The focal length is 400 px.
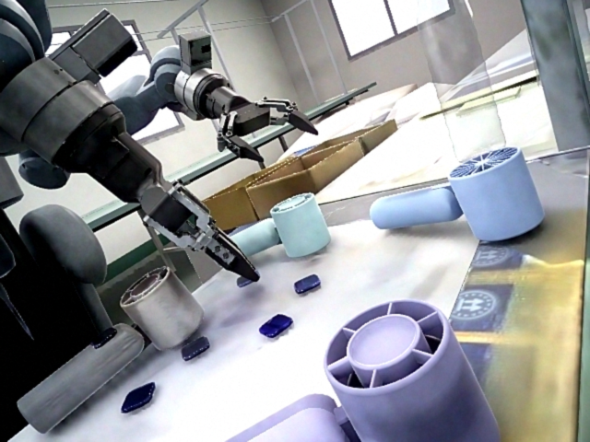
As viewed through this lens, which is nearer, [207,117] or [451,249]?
[451,249]

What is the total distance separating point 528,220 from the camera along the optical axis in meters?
0.290

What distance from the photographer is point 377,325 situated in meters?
0.171

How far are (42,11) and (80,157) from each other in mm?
417

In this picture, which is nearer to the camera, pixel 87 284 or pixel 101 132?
pixel 101 132

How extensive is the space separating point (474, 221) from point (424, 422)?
0.679ft

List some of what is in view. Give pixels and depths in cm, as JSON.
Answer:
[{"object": "parts box", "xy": [230, 206], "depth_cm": 84.4}, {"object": "grey fan", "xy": [162, 293], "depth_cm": 34.5}]

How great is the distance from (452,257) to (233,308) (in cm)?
20.6

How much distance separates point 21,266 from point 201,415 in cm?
37.4

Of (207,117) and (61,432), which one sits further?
(207,117)

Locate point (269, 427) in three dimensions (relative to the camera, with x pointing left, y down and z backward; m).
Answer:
(0.010, 0.083, -0.162)

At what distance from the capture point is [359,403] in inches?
5.57

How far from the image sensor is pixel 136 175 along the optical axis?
339 mm

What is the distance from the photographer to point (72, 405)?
31.1 cm

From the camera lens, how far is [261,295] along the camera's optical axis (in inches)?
15.54

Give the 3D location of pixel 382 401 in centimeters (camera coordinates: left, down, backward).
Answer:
(-2.9, 6.1, -13.6)

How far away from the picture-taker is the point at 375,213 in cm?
40.1

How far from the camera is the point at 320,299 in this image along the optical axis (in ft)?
1.108
